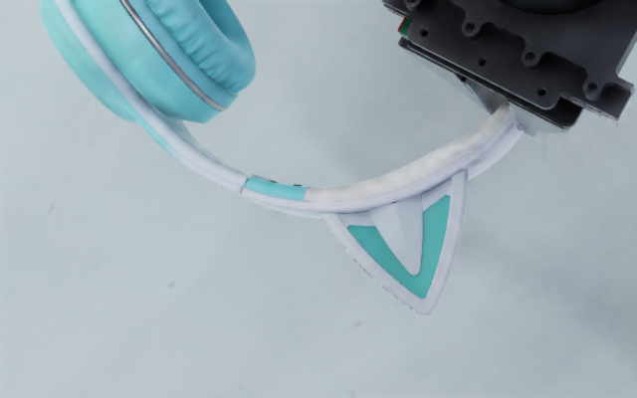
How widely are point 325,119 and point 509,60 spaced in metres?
0.238

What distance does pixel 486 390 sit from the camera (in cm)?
56.4

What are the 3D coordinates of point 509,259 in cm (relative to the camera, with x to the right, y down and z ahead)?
(8.0, 2.5, 59.3)

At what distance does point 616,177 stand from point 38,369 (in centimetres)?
26.2

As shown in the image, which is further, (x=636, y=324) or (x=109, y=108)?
(x=636, y=324)

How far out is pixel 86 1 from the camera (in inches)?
19.74

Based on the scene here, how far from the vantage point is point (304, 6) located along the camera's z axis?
68.9cm

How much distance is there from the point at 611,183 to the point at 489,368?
0.327 ft

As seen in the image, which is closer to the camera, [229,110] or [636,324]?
[636,324]

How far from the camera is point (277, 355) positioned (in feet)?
1.939

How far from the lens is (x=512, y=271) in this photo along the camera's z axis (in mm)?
590

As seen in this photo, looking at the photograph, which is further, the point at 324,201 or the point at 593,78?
the point at 324,201

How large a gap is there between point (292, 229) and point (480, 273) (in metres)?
0.087

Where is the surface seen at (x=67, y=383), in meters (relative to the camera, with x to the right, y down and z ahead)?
(-0.107, 0.079, 0.604)

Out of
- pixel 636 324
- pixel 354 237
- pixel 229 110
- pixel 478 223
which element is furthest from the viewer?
pixel 229 110

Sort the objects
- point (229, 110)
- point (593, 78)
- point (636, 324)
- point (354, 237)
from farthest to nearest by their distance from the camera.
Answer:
point (229, 110)
point (636, 324)
point (354, 237)
point (593, 78)

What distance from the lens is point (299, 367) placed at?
1.922 ft

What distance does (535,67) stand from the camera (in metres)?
0.413

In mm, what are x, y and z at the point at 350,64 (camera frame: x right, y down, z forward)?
(15, -63, 664)

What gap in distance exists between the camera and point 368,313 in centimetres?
59.3

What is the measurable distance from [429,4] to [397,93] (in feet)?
0.737

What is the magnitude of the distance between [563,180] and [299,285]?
0.401 ft

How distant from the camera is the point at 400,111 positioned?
644 mm
